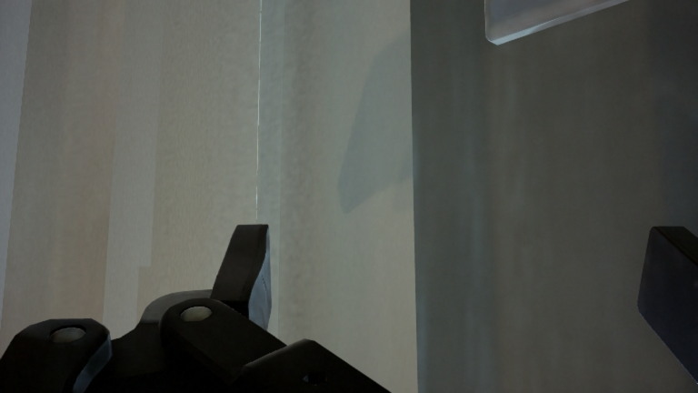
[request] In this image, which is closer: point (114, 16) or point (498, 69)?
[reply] point (114, 16)
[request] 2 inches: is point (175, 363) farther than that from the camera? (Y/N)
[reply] Y
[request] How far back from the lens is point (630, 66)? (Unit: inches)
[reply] 9.5
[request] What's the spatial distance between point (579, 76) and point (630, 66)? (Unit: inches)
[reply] 0.7
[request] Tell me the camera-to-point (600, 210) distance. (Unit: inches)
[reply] 9.4
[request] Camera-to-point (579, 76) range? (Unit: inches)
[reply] 10.0
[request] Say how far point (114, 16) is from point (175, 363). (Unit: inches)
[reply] 6.5
